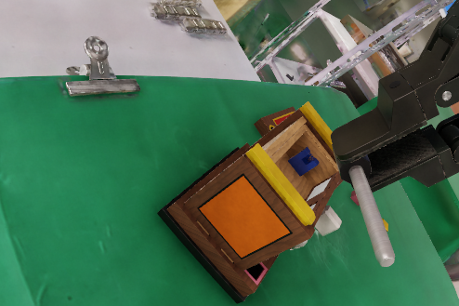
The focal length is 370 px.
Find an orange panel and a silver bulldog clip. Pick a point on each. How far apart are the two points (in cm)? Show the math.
Orange panel: at (228, 212), depth ≈ 25.9 cm
Silver bulldog clip: at (93, 86), depth ≈ 28.6 cm
Difference across the image ≈ 16.3 cm
Depth difference = 28.6 - 25.9 = 2.7 cm
Total distance = sqrt(difference across the image^2 + depth difference^2) = sqrt(16.3^2 + 2.7^2) = 16.5 cm
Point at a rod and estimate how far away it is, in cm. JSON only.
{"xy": [350, 175], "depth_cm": 14.5}
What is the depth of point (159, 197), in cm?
29.3
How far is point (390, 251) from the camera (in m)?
0.109
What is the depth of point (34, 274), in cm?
19.2
